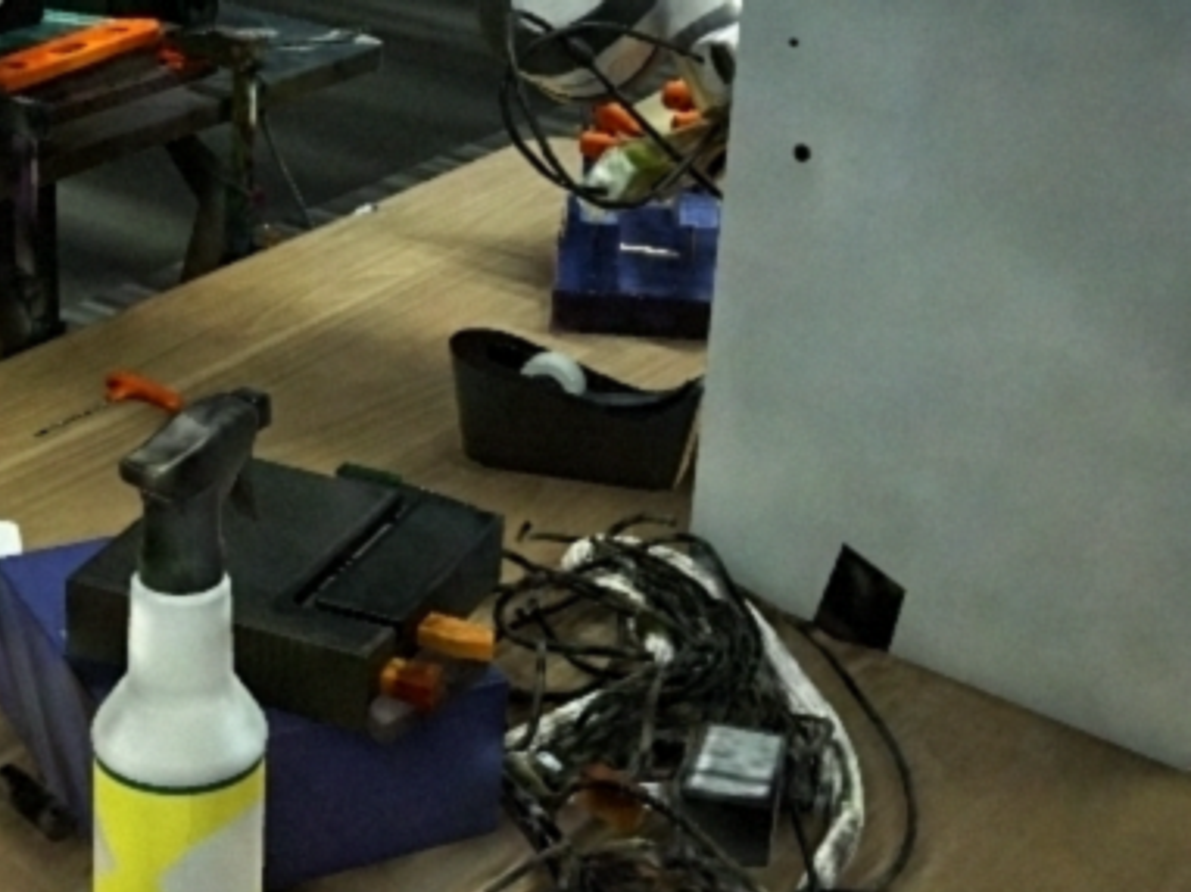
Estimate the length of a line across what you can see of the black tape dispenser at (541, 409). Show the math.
Actual size ≈ 14.6 cm
Edges: (452, 390), (691, 442)
Size in the image = √((691 - 452)² + (442 - 390)²) = 245 px
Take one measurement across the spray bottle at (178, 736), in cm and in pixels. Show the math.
Actual size ≈ 6.8 cm
Edges: (91, 736), (267, 736)
Size in the image = 267 - 91 = 176 px
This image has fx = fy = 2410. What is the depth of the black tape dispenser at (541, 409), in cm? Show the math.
Depth = focal length × actual size / size in the image = 2410 × 14.6 / 245 = 143.6 cm
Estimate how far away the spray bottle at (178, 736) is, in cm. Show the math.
Depth = focal length × actual size / size in the image = 2410 × 6.8 / 176 = 93.1 cm
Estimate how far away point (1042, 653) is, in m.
1.20
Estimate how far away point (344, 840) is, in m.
1.06
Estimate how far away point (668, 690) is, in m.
1.18
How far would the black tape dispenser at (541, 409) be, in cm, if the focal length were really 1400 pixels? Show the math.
Depth = focal length × actual size / size in the image = 1400 × 14.6 / 245 = 83.4 cm
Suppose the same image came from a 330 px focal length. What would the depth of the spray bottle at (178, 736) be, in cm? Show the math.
Depth = focal length × actual size / size in the image = 330 × 6.8 / 176 = 12.8 cm
